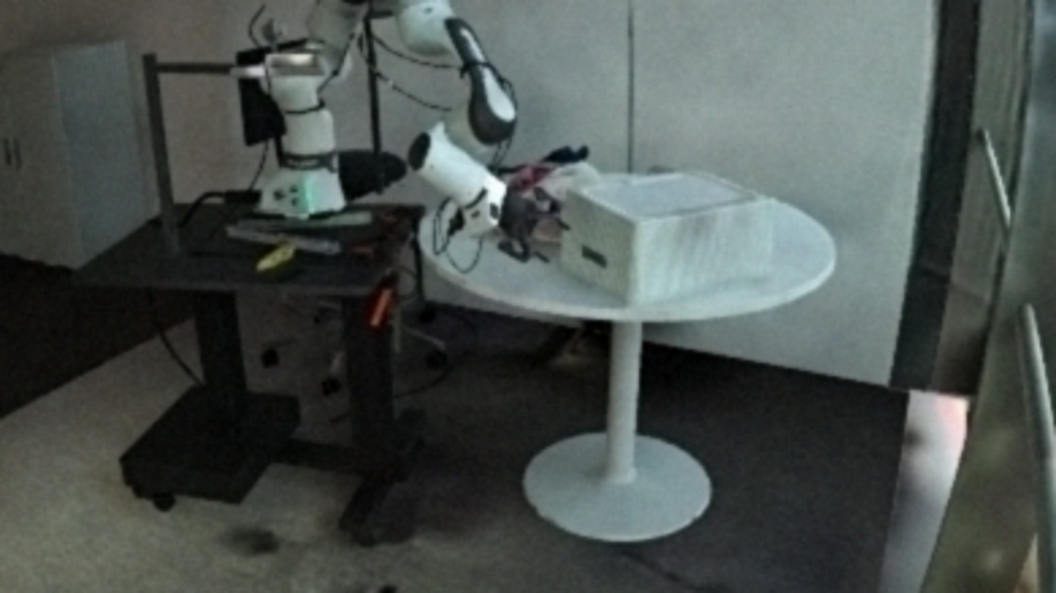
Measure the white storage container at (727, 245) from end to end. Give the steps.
Actual size ~ 44.8 cm
Opposite edges: (560, 252), (771, 222)
Apparent size = sqrt((771 - 560)**2 + (252 - 222)**2) = 213 px
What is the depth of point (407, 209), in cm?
222.1
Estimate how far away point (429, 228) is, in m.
2.179
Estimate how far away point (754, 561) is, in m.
2.024
